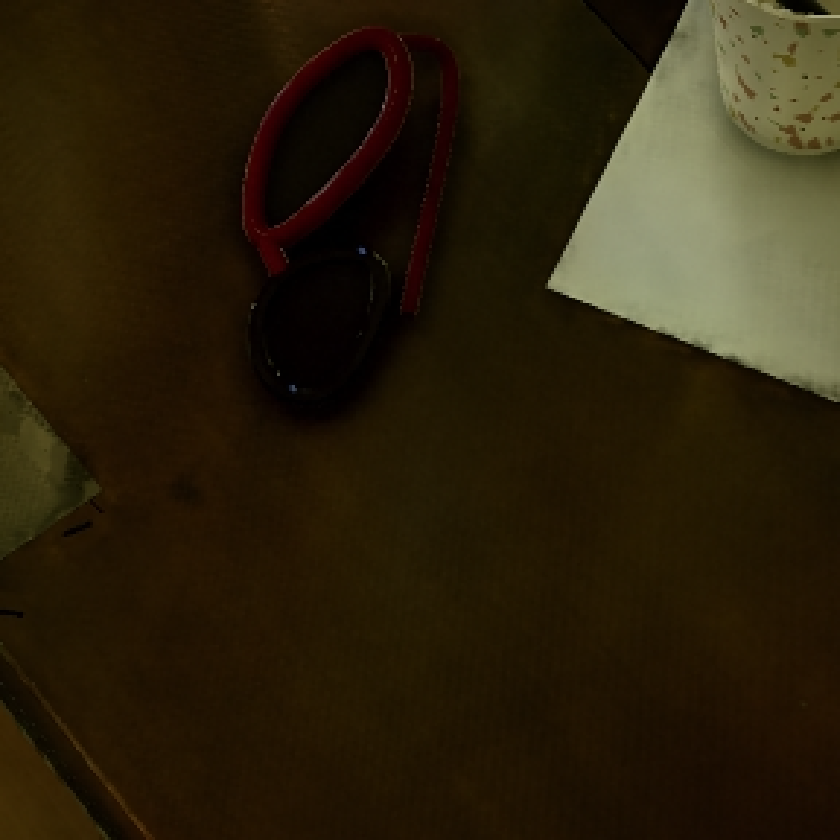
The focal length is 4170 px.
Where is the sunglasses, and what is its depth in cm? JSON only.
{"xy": [316, 333], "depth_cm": 145.7}
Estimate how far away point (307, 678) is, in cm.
140.3
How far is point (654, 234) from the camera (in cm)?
147.5
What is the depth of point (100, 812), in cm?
139.2
